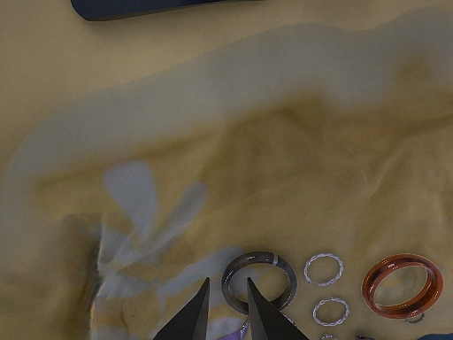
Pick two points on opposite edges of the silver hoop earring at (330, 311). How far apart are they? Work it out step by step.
Actual size ≈ 3.8 cm
Opposite edges: (314, 316), (348, 306)
Size in pixels = √((348 - 314)² + (316 - 306)²) = 35 px
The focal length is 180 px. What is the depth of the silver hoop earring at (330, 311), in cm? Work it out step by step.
Distance from the camera = focal length · actual size / size in pixels = 180 · 3.8 / 35 = 19.5 cm
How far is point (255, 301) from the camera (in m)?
0.13
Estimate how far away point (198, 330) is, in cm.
11.1
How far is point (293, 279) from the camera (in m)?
0.17
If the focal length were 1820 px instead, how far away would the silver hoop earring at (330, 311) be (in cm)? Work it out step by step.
Distance from the camera = focal length · actual size / size in pixels = 1820 · 3.8 / 35 = 197.6 cm
